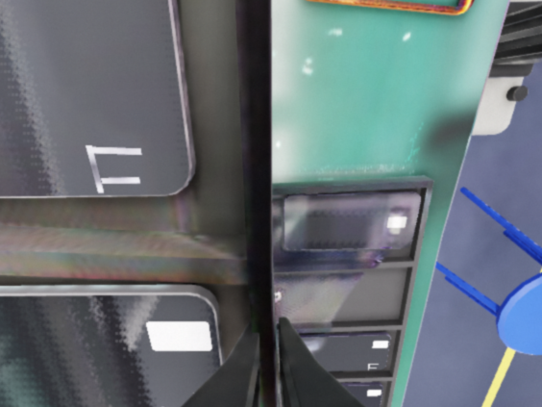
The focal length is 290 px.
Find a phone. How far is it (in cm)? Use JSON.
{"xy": [348, 211], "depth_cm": 34.8}
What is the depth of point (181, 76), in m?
0.071
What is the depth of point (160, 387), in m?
0.116
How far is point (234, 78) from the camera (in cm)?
7.7
